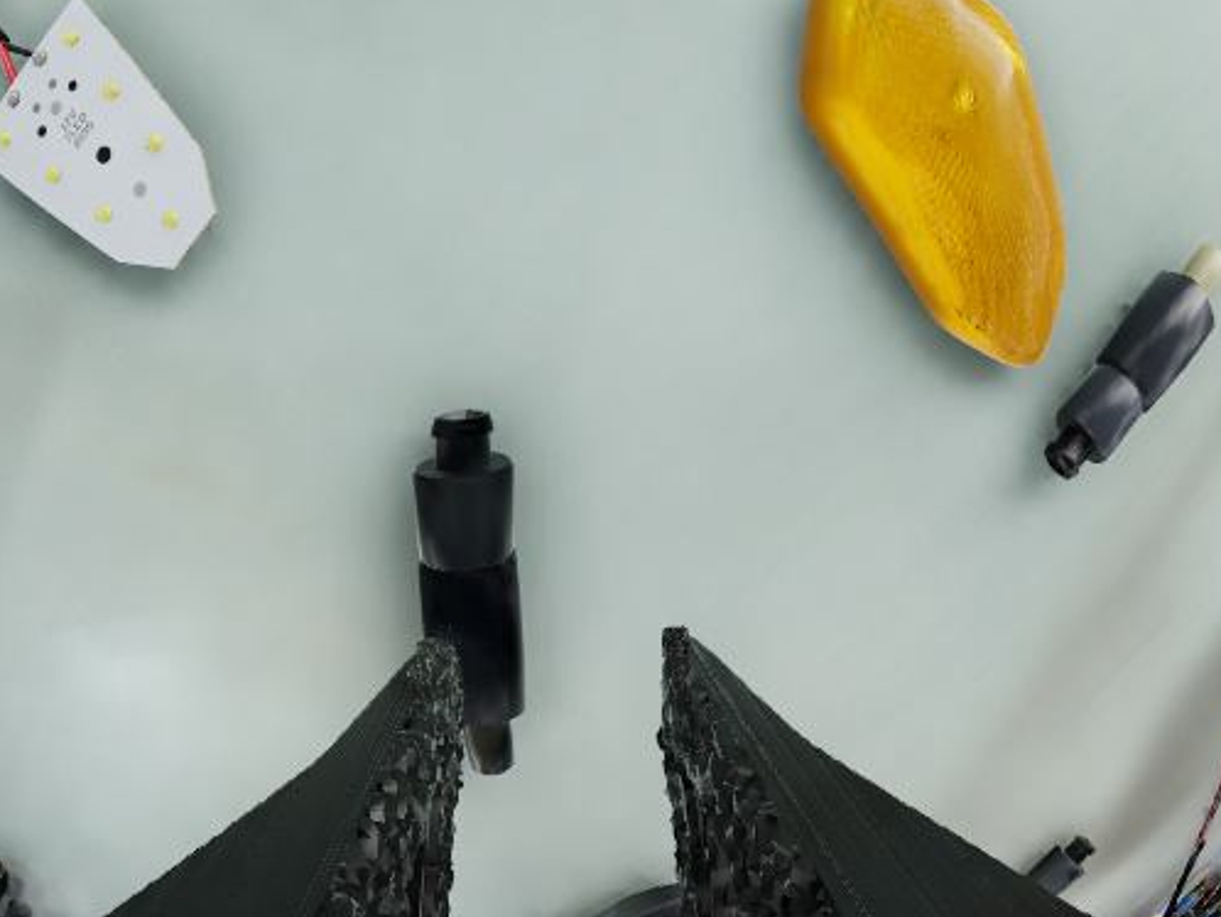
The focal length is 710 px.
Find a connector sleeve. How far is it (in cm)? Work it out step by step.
Pixel: (449, 560)
Edges: (419, 596), (519, 589)
Apparent size = √((519 - 419)² + (596 - 589)²) = 100 px
Real size ≈ 1.6 cm
Distance from the camera = focal length × real size / apparent size = 710 × 1.6 / 100 = 11.4 cm
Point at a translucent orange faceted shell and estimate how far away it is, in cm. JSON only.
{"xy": [937, 123], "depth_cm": 9.1}
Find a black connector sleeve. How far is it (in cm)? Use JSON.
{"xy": [1143, 342], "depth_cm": 10.4}
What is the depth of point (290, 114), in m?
0.100
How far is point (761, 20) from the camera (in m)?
0.098
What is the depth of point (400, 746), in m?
0.068
